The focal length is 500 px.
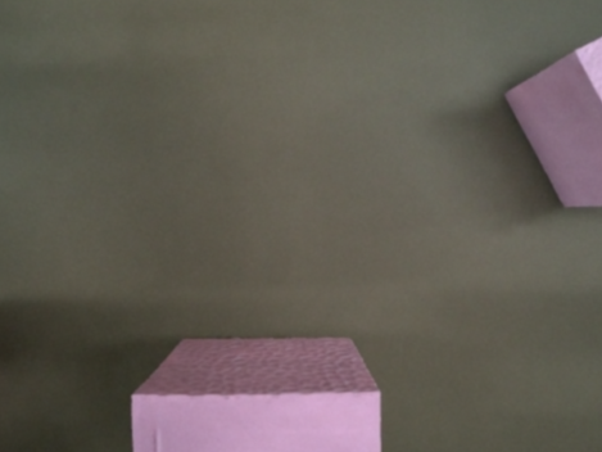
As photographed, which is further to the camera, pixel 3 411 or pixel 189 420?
pixel 3 411

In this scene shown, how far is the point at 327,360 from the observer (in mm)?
152

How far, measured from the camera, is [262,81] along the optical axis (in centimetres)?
23.7

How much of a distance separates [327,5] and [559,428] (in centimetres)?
22.5

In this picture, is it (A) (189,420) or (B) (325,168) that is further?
(B) (325,168)

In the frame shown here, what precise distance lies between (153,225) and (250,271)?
5.2 cm

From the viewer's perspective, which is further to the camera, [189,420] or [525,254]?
[525,254]

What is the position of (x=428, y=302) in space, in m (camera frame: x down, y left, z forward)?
(0.036, -0.059, 0.242)

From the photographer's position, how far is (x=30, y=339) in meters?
0.239

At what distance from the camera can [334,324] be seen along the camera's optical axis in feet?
0.792

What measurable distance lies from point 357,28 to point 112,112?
0.409 feet

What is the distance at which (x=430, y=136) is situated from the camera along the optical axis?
0.240m

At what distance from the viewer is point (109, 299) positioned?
9.41 inches

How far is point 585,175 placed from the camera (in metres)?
0.211

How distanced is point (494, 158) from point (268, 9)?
0.422 ft

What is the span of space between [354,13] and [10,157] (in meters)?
0.180

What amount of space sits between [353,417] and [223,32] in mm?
186

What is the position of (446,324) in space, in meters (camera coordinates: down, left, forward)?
(0.046, -0.068, 0.242)

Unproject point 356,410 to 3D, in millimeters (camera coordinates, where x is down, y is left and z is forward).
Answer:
(44, -13, 123)

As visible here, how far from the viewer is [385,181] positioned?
24.0 centimetres

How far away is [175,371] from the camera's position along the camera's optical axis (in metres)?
0.142
